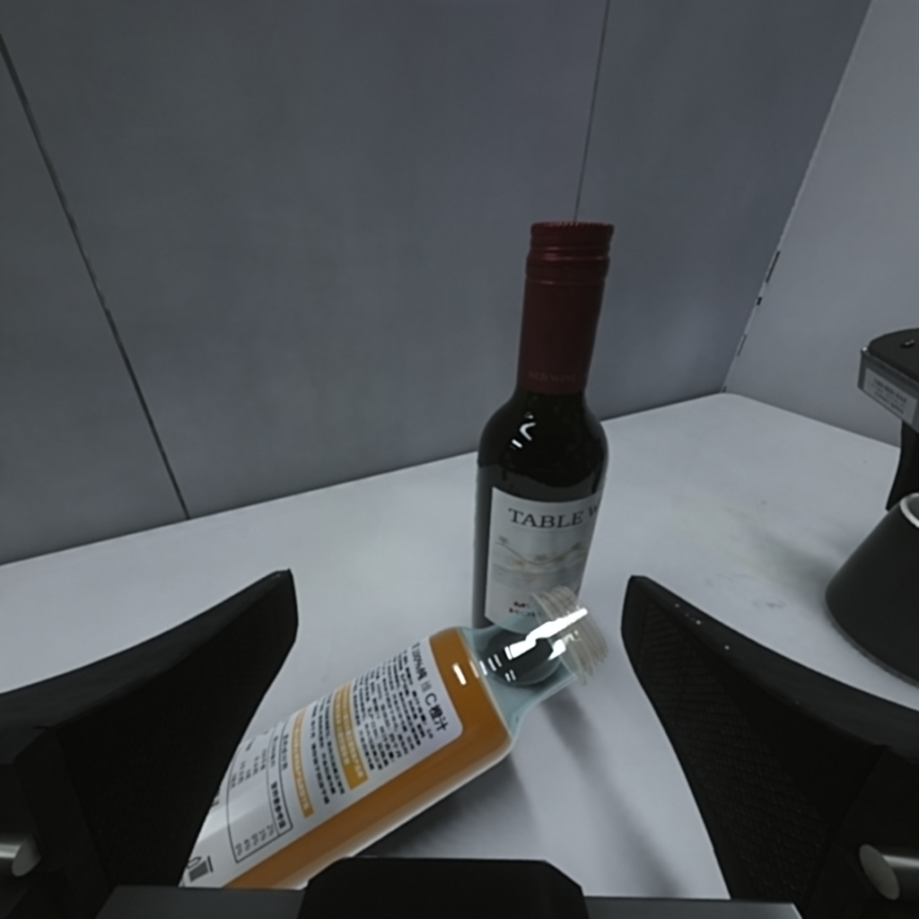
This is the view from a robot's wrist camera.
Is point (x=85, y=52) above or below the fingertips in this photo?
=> above
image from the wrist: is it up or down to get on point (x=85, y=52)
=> up
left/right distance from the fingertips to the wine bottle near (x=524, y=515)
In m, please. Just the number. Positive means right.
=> +0.028
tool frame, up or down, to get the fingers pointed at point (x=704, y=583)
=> down
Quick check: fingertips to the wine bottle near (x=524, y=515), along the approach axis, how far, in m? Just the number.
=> 0.053
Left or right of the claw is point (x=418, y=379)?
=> left
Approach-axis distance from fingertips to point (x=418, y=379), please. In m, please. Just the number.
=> 0.309
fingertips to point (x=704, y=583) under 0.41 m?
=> yes
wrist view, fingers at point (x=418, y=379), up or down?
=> up
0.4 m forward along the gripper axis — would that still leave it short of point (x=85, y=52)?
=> no
